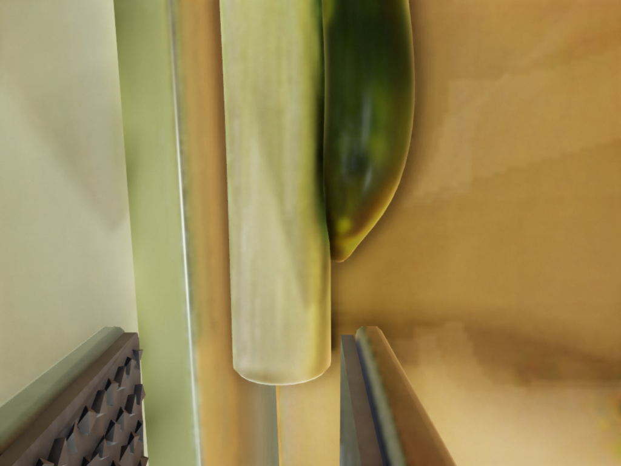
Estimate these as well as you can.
- Relative to the camera, is point 454,238 nearer than point 346,393?
A. No B. Yes
- A.
- Please determine whether point 52,452 is closer to the camera than point 543,332.
A. No B. Yes
- B.
- point 281,387 vs the dark green chilli at 359,46, which is further away
A. the dark green chilli at 359,46 B. point 281,387
- B.
- depth of point 330,131
A. 11 centimeters B. 104 centimeters C. 23 centimeters D. 48 centimeters
- A.
- I want to know how far point 225,96 is from the camera.
A. 11 centimeters B. 6 centimeters
- A.
